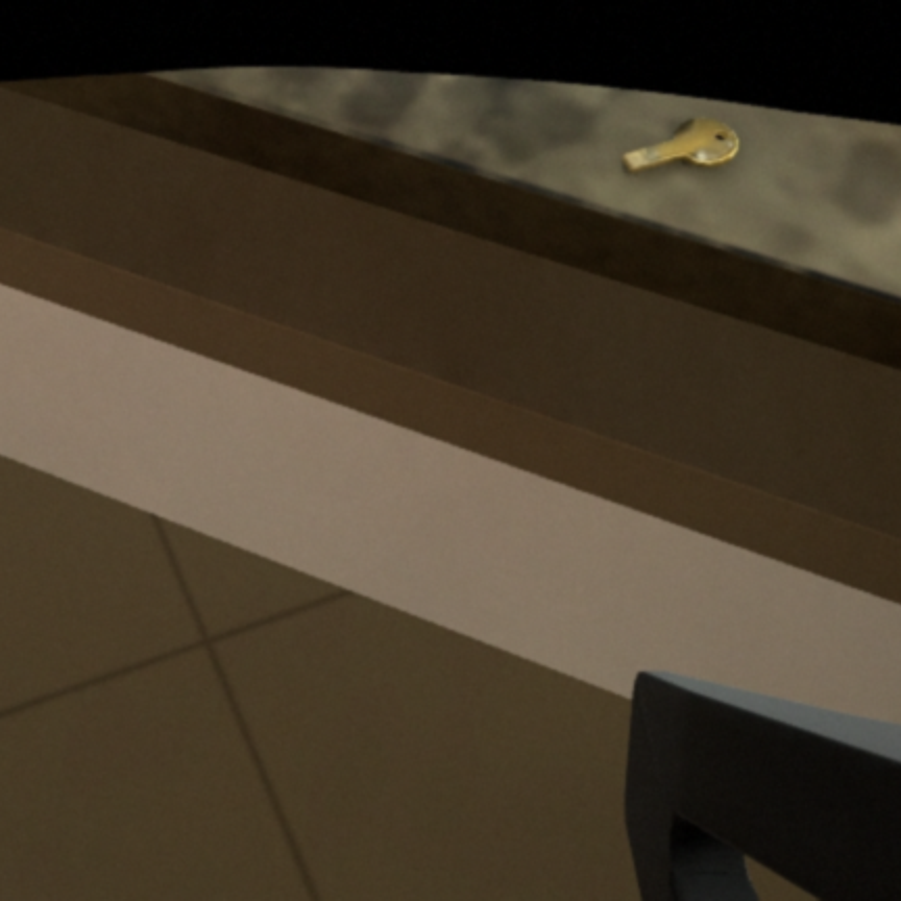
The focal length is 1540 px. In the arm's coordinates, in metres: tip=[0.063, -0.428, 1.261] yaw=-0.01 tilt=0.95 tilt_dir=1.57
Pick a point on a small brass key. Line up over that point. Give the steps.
Small brass key: pixel (687, 136)
Going straight down, the gripper lands: below the image
Gap right in the image ≈ 0.123 m
Gap up in the image ≈ 0.275 m
Image right, in the arm's axes = (cos(yaw), sin(yaw)) = (cos(-0.01), sin(-0.01)) = (1.000, -0.010)
Image up, in the arm's axes = (-sin(yaw), cos(yaw)) = (0.010, 1.000)
Move = gap right × image right + gap up × image up = 0.123 × (1.000, -0.010) + 0.275 × (0.010, 1.000) = (0.126, 0.274) m
New position = tip + move = (0.063, -0.428) + (0.126, 0.274) = (0.189, -0.154) m
Distance to move = √(0.126² + 0.274²) = 0.302 m
Lined up already (within 0.02 m)? 0.302 ≥ 0.02, so no
